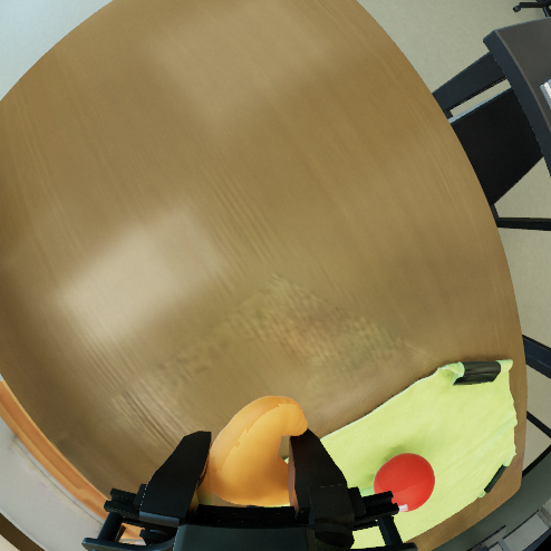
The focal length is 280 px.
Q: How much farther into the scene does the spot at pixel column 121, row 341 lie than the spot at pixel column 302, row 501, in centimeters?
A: roughly 9.8 centimetres
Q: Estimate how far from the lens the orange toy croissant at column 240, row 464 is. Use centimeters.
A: roughly 8.7 centimetres
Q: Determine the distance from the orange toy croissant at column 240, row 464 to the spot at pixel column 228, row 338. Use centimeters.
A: roughly 9.0 centimetres
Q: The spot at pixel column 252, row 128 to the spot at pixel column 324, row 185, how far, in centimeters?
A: roughly 5.3 centimetres
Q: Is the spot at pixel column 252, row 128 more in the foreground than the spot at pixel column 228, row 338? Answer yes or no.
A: yes
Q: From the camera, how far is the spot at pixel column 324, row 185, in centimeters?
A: roughly 15.6 centimetres
